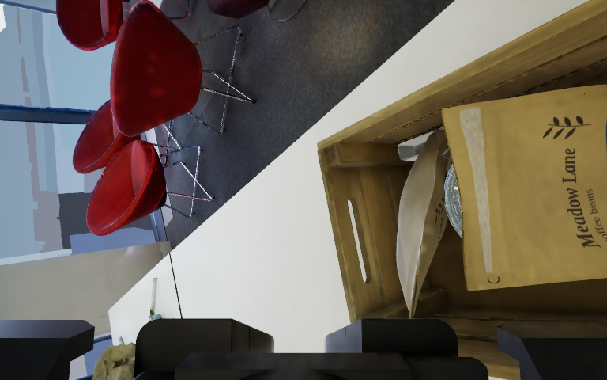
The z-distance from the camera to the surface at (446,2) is 114 centimeters.
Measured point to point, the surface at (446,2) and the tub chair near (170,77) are 134 centimeters apart.
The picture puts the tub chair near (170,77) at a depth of 181 centimeters.
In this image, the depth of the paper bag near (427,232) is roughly 28 centimeters.
